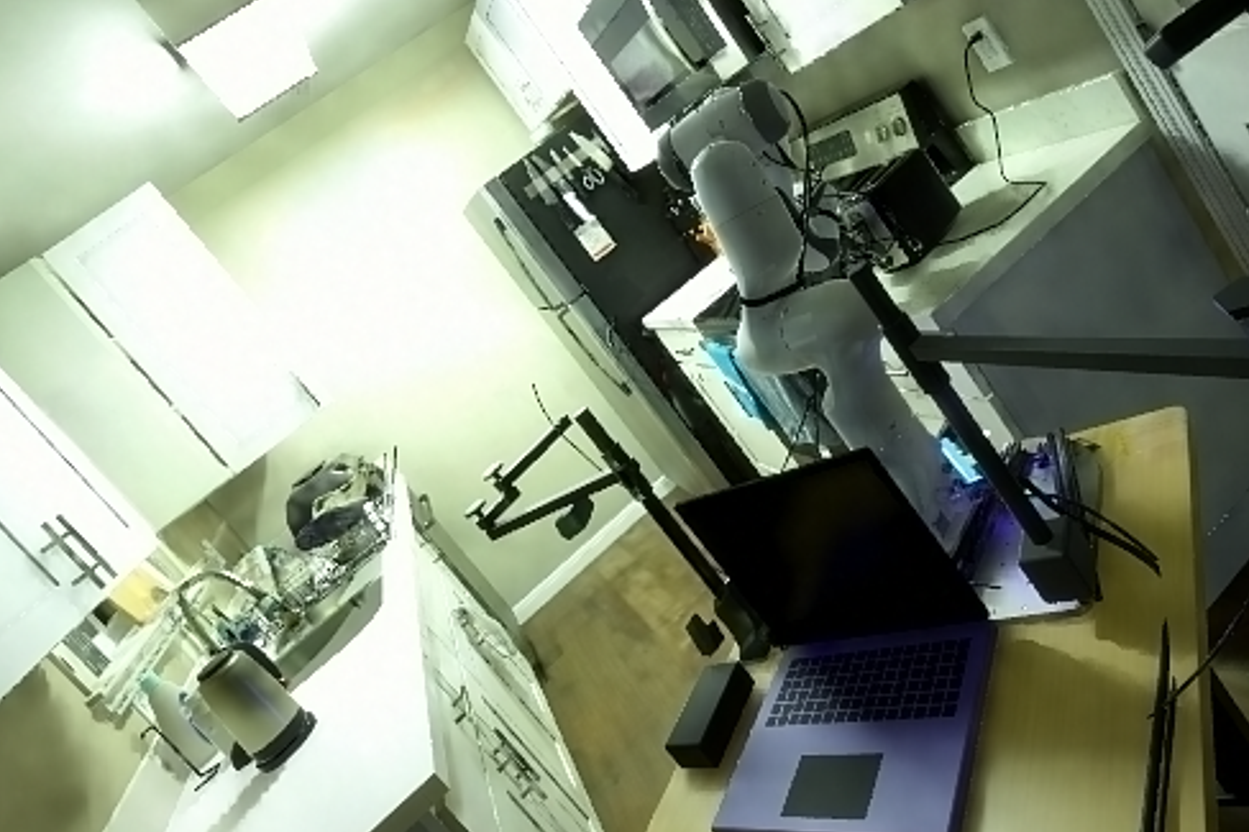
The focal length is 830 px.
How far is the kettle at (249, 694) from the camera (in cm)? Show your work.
Actual size ≈ 24.7 cm
Endpoints: (217, 655), (296, 752)
Size in the image = √((296 - 217)² + (752 - 655)²) = 125 px
Depth = focal length · actual size / size in the image = 830 · 24.7 / 125 = 164.0 cm
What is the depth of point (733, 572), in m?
1.195
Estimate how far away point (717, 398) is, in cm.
314.8
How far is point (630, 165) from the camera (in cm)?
318.0
